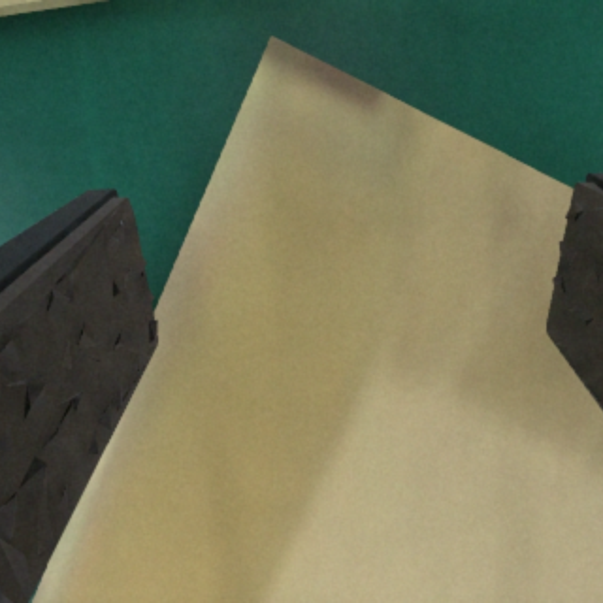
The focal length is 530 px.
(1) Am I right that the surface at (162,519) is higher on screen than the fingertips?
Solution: no
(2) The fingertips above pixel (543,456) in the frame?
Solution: yes
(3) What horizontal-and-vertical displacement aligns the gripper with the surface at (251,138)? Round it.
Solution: 0.02 m left and 0.01 m up
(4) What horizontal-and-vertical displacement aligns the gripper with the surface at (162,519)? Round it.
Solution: 0.04 m left and 0.08 m down
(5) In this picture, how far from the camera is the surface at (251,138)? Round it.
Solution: 0.11 m
